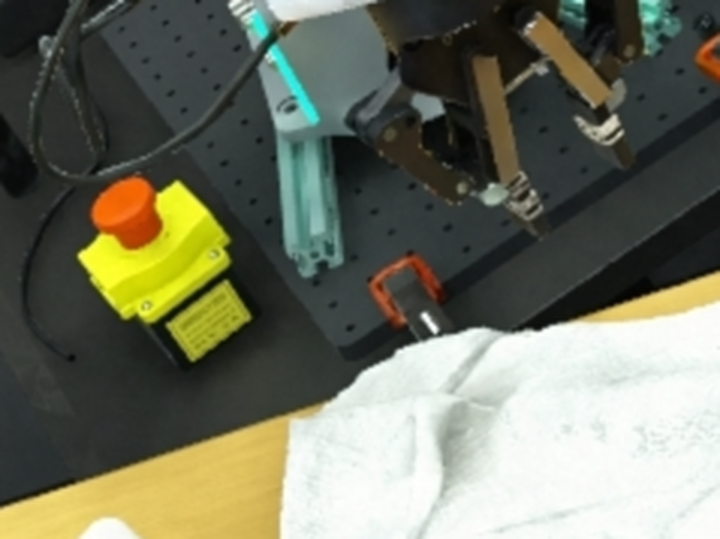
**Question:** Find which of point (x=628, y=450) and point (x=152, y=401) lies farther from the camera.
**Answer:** point (x=152, y=401)

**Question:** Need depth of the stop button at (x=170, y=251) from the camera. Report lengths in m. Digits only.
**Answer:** 1.54

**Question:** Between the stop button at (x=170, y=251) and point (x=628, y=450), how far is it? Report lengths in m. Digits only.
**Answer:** 0.35

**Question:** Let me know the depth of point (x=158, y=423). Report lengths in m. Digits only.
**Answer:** 1.55

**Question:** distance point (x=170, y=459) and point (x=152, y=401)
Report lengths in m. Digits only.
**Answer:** 0.12

